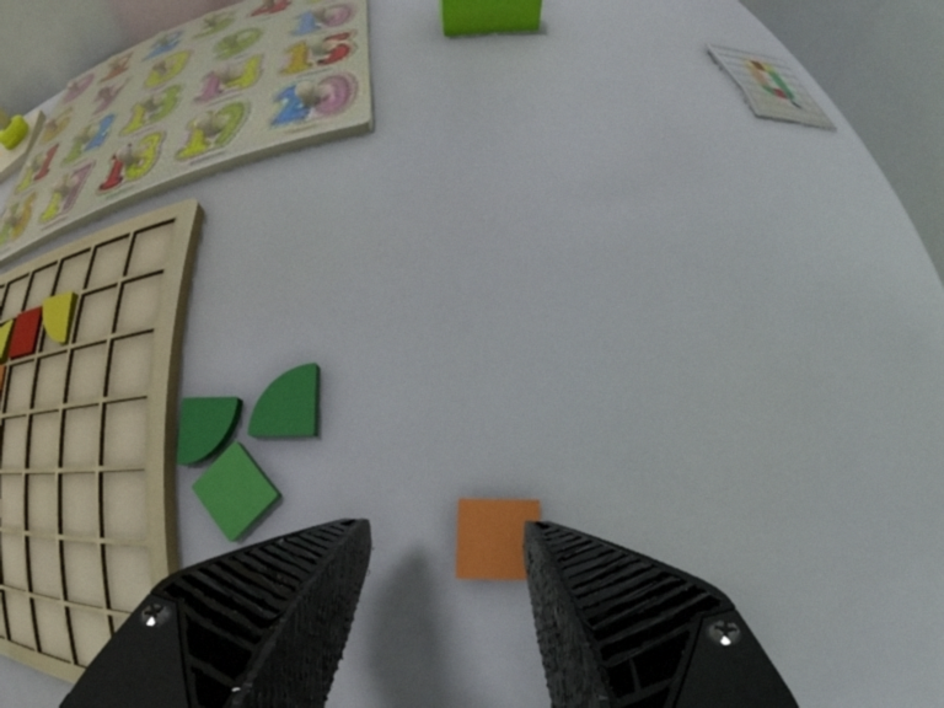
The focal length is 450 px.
To line the gripper up with the point at (x=138, y=376) in its own frame, it must move 25 mm up.
Relative to the jaws, the side-to-side position of the wooden number puzzle board at pixel (x=264, y=65) is 115 mm to the left.
The depth at the point at (x=28, y=392) is 151 mm.
In the wrist camera view, aligning the jaws with the small picture card takes a move of 221 mm to the right and 223 mm up.
The straight-line distance between the gripper tips and the point at (x=129, y=272) is 193 mm.
The end effector points straight at the point at (x=28, y=392) after shifting 221 mm to the left and 16 mm up.
